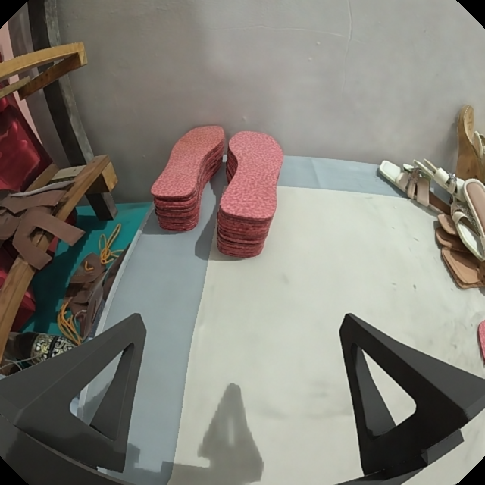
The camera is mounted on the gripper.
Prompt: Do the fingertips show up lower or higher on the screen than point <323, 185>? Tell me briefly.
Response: In the photo, the fingertips appear lower than point <323, 185>.

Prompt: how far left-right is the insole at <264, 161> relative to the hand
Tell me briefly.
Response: 3.2 cm to the right, roughly.

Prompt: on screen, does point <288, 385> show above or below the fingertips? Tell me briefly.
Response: Point <288, 385> appears below the fingertips in the image.

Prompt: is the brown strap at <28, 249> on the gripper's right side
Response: No

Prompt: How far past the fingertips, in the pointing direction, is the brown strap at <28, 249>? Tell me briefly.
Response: Looks like 11.0 cm.

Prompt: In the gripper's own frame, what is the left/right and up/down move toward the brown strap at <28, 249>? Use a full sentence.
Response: The gripper should go 29.6 cm to the left and 2.1 cm down.

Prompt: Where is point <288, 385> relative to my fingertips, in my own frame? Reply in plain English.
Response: Roughly 4.1 cm to the right, 11.1 cm down and 2.4 cm forward.

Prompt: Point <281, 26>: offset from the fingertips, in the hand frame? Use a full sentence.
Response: Point <281, 26> is 6.8 cm to the right, 30.4 cm up and 32.2 cm forward.

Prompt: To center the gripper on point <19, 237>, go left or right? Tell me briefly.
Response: Left for point <19, 237>.

